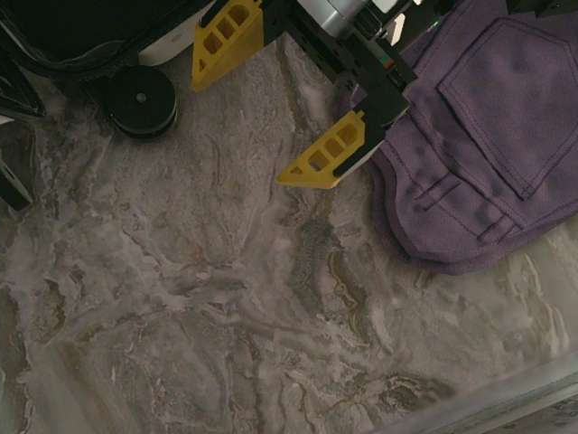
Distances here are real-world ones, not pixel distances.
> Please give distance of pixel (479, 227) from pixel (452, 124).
A straight line from pixel (479, 227) to pixel (452, 124) would be 96 mm long.
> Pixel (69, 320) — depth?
The distance from the camera to pixel (69, 320) is 531 mm.
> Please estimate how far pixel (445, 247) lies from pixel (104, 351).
The direct distance between pixel (445, 247) and pixel (104, 351) works out to 304 mm.
